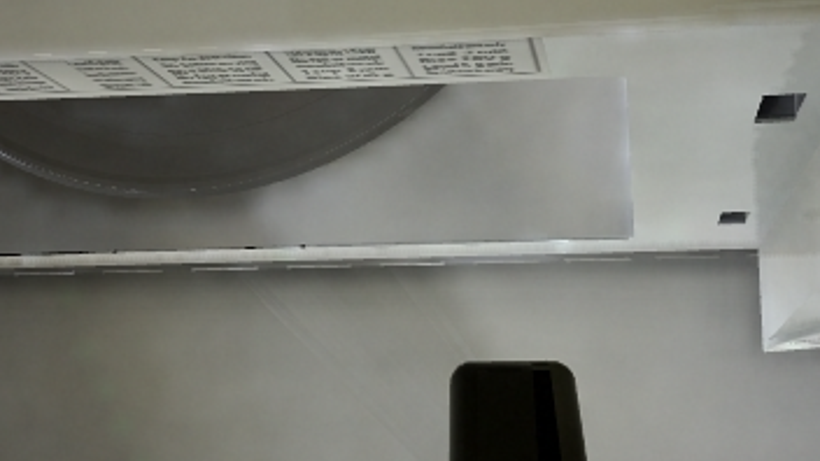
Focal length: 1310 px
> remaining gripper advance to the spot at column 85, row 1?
About 12.4 centimeters.
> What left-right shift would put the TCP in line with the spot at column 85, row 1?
Left 7.0 centimeters.
